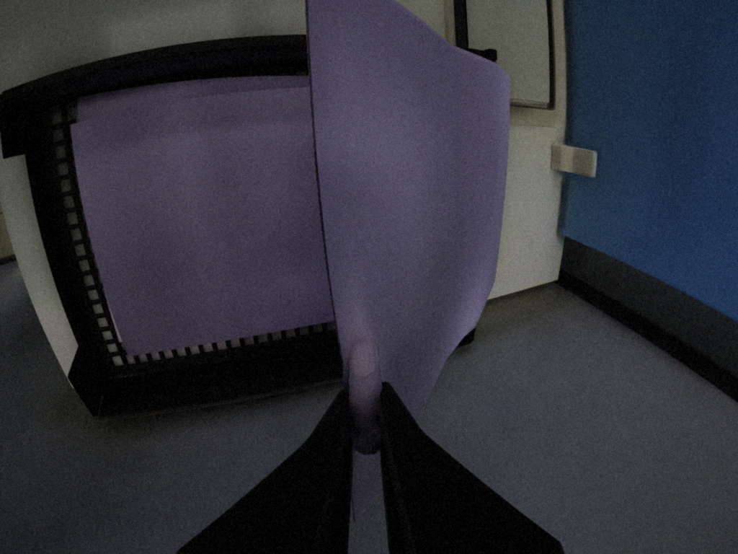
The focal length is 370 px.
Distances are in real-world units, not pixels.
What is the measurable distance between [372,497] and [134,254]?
0.251 metres

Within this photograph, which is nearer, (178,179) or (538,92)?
(178,179)

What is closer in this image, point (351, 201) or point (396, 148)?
point (351, 201)

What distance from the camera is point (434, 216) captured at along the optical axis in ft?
0.559

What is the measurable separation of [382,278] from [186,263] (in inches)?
8.81

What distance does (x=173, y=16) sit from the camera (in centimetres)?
20.3

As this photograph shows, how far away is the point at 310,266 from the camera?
1.046 ft

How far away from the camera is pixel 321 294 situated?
0.333 meters

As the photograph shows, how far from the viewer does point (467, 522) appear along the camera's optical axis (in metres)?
0.043

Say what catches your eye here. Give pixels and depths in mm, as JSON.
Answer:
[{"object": "white paper sheet", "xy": [406, 112], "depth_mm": 123}, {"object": "black letter tray", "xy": [132, 399], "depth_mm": 276}]

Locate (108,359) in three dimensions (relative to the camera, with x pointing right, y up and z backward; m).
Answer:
(-0.248, -0.079, -0.284)

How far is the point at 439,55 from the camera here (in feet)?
0.499

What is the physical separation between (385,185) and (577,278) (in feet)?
1.441

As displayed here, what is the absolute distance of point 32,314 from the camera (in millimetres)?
452

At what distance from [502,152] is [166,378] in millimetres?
366

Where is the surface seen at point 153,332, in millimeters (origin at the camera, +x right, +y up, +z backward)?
(-193, -50, -289)

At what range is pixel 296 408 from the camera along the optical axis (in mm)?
301

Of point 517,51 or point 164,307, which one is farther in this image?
point 517,51
